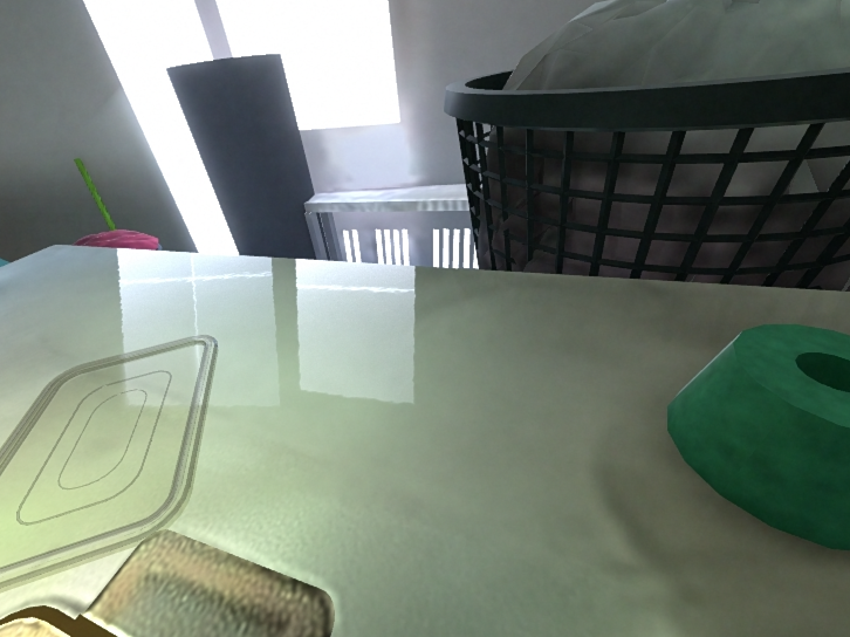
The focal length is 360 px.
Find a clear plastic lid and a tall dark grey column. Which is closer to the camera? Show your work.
Clear plastic lid: at (81, 450), depth ~ 16.9 cm
Tall dark grey column: at (268, 145), depth ~ 98.8 cm
Depths: 16.9 < 98.8
Answer: clear plastic lid
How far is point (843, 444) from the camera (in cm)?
9.9
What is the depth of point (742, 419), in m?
0.117
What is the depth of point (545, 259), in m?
0.335
